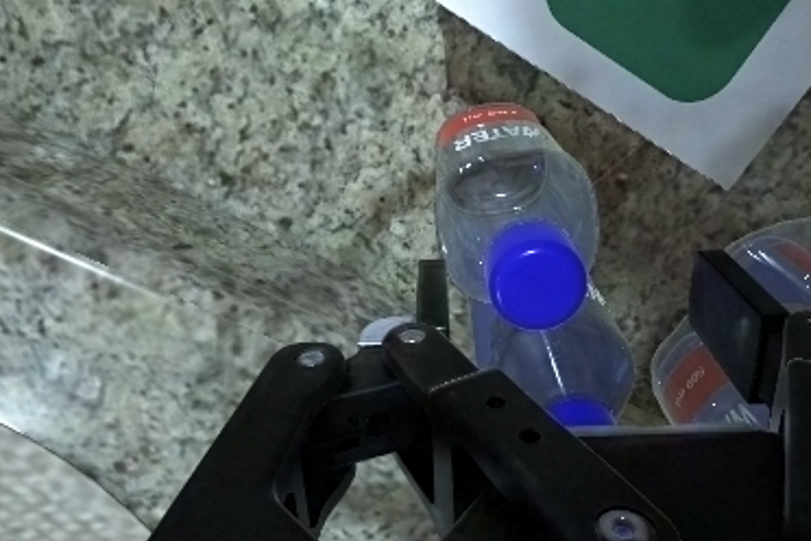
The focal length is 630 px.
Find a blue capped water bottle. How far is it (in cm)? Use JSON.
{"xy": [487, 188], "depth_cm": 22.2}
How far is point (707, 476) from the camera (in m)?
0.087
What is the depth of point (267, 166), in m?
0.360
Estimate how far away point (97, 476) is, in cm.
28.4
